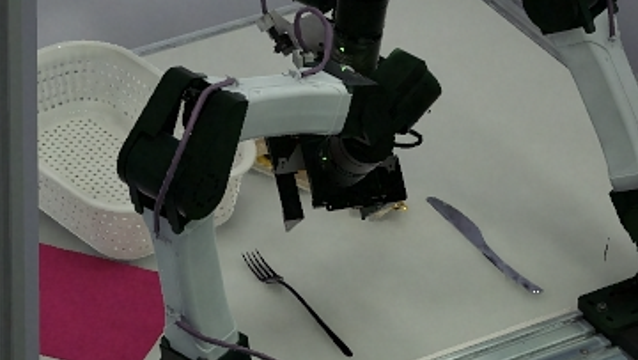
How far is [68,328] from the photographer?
369.6 centimetres

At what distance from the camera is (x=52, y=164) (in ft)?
13.01

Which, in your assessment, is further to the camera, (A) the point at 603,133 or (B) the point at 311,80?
(A) the point at 603,133

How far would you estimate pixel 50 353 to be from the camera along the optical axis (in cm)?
365.5

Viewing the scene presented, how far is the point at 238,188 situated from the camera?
3.87 metres

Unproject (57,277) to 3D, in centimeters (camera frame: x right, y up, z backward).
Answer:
(-29.3, -10.9, -377.6)

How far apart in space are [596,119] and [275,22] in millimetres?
430

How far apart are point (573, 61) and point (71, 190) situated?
1.903 ft

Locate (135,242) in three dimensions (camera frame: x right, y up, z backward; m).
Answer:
(-0.206, -0.070, -3.791)

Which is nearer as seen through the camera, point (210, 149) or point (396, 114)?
point (210, 149)

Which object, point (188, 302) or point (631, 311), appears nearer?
point (188, 302)

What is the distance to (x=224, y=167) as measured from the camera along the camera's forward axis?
10.657 feet

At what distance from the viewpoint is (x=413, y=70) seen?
3480mm

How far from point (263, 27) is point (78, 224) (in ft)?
1.04

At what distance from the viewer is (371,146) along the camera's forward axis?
11.275 feet

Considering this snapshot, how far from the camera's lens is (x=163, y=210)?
3278 mm

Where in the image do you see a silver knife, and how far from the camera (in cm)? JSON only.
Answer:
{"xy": [477, 240], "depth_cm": 387.0}

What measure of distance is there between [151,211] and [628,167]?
0.64 metres
